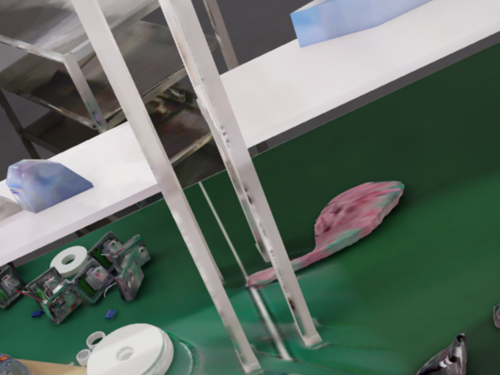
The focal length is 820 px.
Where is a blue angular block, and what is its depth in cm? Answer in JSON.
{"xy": [48, 176], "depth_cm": 150.2}
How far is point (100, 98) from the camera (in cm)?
243.0
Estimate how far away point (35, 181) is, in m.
1.504
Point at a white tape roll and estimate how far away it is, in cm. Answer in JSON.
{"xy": [141, 338], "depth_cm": 185.1}
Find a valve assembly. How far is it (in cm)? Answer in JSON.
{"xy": [96, 285], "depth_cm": 207.7}
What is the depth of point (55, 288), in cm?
210.6
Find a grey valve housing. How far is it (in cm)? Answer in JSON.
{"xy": [4, 282], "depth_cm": 220.8}
